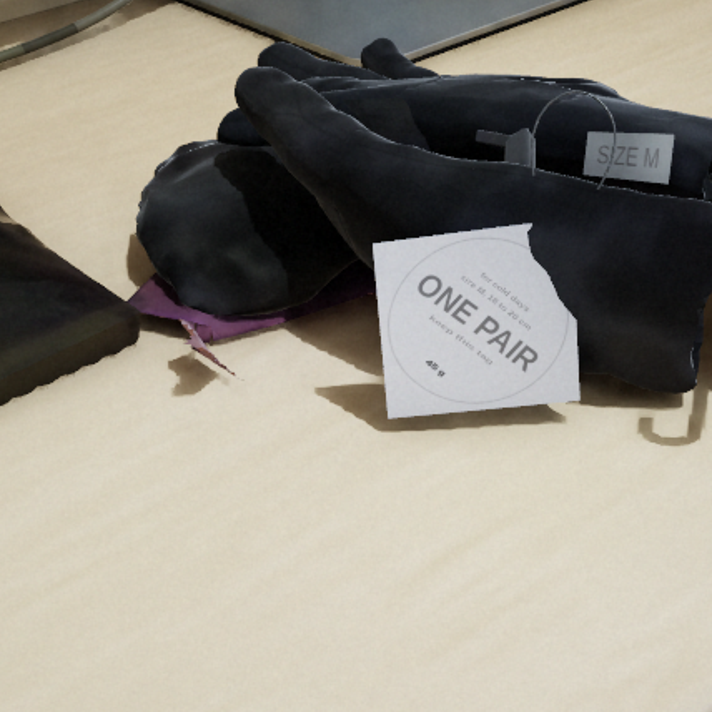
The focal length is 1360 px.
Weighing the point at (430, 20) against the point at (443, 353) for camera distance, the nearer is the point at (443, 353).
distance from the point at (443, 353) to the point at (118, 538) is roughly 4.4 inches
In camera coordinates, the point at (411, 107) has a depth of 19.1 inches.
